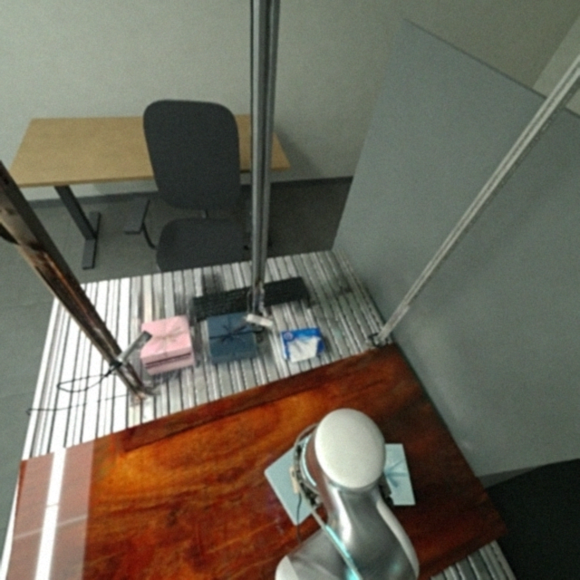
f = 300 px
does the pink gift box at pixel column 170, row 337 exceed 39 centimeters in distance from the camera
Answer:
Yes
does the blue tissue pack at pixel column 296, row 346 exceed 200 centimeters in distance from the camera
Answer:
No
does the spot at pixel column 340, row 331 exceed 300 centimeters in distance from the camera
Answer:
No
does the spot at pixel column 171, row 193 exceed 80 centimeters in distance from the camera
Answer:
Yes
does the spot at pixel column 535, row 261 exceed 27 centimeters in distance from the camera
Answer:
Yes
does the spot at pixel column 143, row 155 exceed 100 centimeters in distance from the camera
Answer:
Yes
Find the depth of the spot at pixel column 11, row 567.
Answer:
70.2 centimeters from the camera.
How far into the scene is the spot at pixel column 236, row 539, counting from the camera?
Answer:
77.1 centimeters, roughly.
